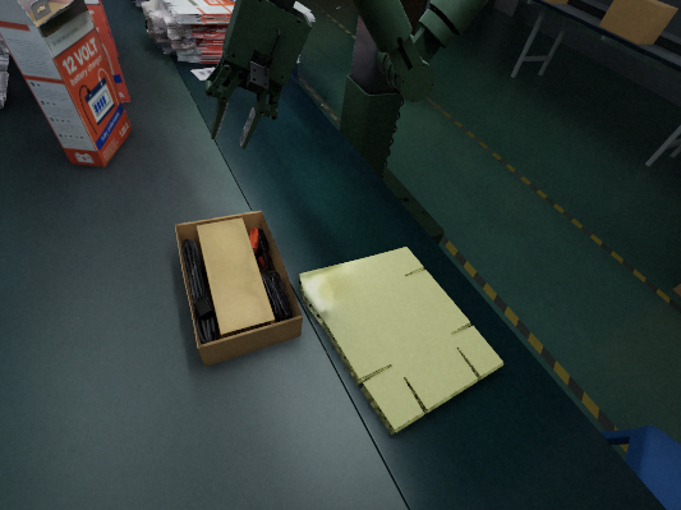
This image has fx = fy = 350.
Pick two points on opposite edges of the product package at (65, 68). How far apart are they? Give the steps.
Physical span ≈ 17.1 cm
Edges: (30, 89), (102, 48)
Span in the image = sqrt((102 - 30)^2 + (89 - 48)^2) = 83 px
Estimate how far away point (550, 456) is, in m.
0.558
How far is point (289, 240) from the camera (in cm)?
74.6
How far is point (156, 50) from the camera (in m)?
1.186
